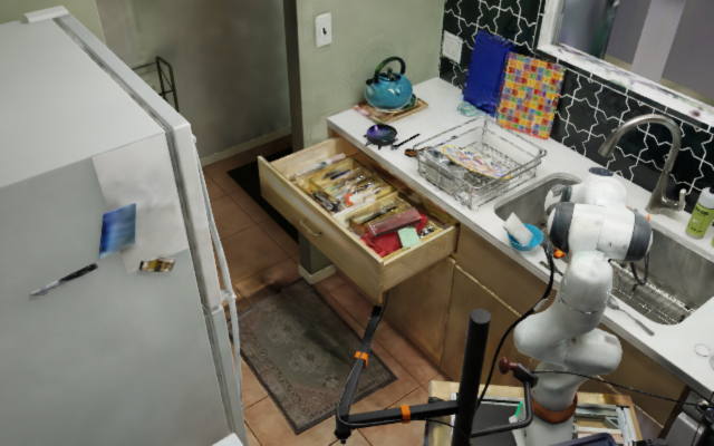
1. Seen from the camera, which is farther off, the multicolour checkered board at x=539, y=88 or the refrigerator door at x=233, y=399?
the multicolour checkered board
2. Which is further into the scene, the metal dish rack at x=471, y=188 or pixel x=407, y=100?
pixel x=407, y=100
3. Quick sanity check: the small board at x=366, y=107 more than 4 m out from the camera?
no
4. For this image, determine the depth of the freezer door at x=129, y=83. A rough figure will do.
1.5 m
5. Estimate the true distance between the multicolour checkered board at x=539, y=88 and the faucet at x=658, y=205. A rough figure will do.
0.7 m
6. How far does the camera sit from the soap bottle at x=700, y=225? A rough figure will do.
2.2 m
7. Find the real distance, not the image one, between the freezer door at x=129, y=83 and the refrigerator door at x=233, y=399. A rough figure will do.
1.0 m
